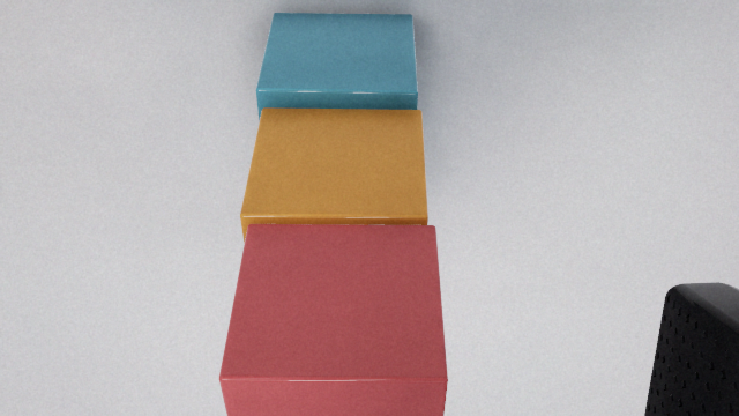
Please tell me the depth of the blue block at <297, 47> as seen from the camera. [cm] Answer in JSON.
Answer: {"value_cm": 20.6}
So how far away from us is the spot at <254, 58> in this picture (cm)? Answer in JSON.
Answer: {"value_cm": 23.1}
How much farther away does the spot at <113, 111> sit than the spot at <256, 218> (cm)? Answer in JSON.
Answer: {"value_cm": 8.0}
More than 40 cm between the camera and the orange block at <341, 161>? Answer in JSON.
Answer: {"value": false}
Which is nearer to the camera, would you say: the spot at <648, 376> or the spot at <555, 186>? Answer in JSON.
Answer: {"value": "spot at <555, 186>"}
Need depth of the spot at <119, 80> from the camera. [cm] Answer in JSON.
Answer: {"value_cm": 23.7}
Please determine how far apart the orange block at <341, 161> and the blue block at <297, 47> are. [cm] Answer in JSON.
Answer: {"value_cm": 4.4}
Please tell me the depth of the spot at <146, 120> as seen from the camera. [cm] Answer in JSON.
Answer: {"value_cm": 24.7}
